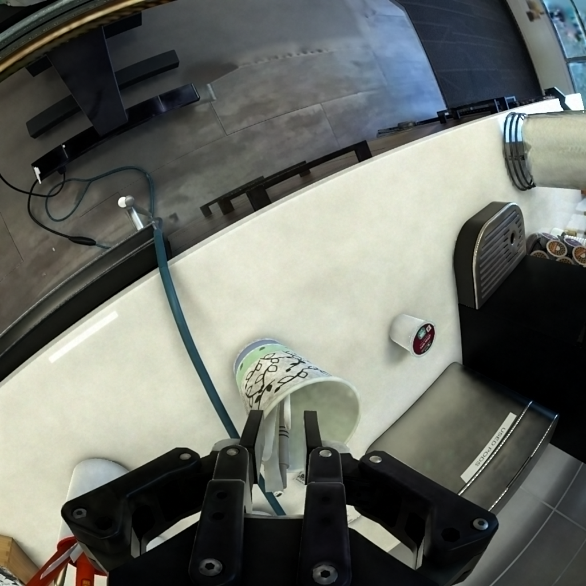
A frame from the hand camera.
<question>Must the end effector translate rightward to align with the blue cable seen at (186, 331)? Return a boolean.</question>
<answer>false</answer>
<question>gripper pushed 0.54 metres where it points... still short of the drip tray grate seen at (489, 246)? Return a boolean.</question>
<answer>false</answer>
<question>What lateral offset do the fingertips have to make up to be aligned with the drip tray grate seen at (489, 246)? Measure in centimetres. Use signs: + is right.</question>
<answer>+29.4</answer>
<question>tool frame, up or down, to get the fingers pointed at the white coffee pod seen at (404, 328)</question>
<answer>up</answer>
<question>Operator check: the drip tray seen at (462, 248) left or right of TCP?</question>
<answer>right</answer>
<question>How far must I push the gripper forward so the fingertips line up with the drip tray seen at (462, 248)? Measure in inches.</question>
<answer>9.3</answer>
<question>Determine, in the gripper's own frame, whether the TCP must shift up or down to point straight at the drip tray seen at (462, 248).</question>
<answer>up</answer>
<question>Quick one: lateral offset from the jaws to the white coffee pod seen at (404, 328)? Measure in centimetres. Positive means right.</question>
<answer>+14.1</answer>
